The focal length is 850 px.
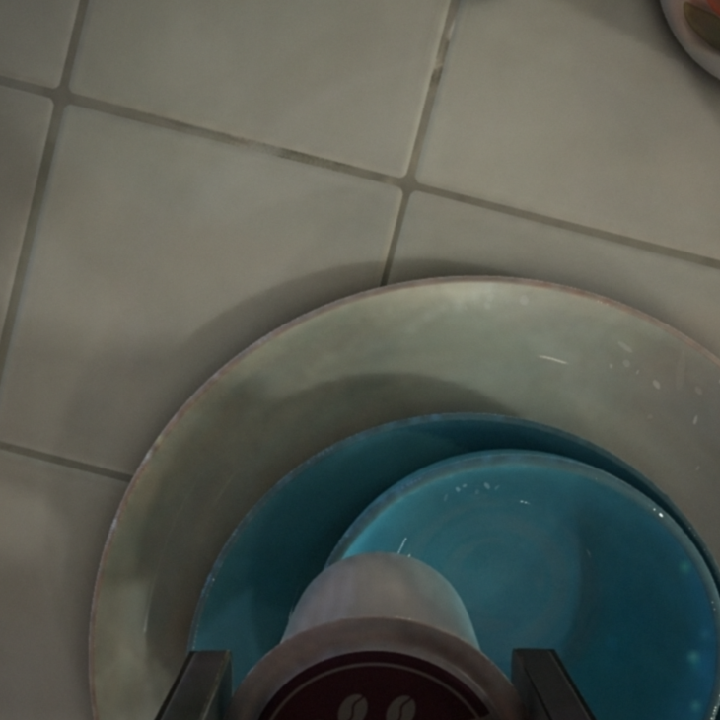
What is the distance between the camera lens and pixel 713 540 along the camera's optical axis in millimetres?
260

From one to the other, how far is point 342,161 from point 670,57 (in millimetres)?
106

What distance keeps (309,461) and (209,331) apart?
0.230ft

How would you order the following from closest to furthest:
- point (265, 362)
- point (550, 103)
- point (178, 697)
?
point (178, 697)
point (265, 362)
point (550, 103)

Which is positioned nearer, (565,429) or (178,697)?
(178,697)

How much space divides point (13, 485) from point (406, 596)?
170mm

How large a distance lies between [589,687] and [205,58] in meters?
0.220

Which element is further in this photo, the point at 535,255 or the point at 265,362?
the point at 535,255

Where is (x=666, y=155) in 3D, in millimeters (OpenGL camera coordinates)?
(95, 63, -265)

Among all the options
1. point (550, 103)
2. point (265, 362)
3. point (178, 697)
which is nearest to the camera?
point (178, 697)

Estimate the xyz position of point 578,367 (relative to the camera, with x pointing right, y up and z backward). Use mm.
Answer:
(65, -2, -255)

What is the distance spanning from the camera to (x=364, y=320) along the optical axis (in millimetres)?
244

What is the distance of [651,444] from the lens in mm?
259

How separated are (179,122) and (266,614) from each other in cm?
15.3

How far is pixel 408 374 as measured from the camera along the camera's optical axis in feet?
0.850

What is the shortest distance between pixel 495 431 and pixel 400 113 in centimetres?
10.6

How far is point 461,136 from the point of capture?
266mm

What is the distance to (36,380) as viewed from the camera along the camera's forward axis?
0.271 meters

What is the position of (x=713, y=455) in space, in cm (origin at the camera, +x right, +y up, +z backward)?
(10.5, -2.8, -25.4)

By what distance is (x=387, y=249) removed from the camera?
0.879ft

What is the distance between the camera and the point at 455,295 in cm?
24.0

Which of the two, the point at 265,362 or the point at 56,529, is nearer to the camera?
the point at 265,362

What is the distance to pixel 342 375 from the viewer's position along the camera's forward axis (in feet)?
0.843
